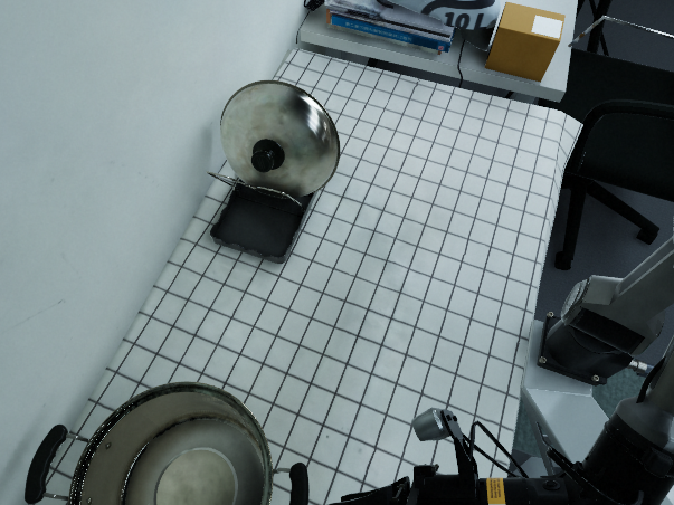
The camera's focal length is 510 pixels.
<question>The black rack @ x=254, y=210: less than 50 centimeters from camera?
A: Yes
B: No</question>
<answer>B</answer>
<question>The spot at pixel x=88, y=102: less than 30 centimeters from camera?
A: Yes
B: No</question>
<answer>B</answer>
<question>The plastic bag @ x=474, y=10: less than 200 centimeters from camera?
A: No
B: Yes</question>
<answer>B</answer>
